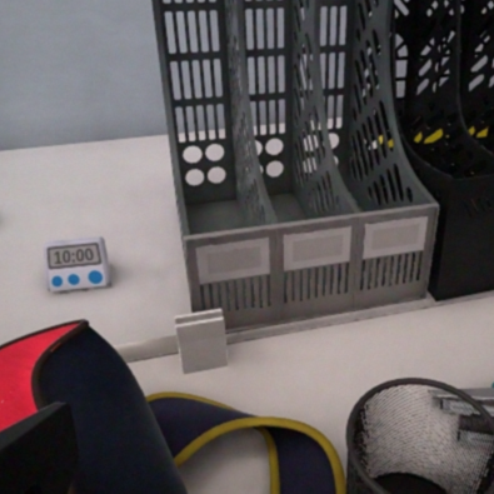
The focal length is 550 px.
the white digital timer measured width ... 6.1 cm.
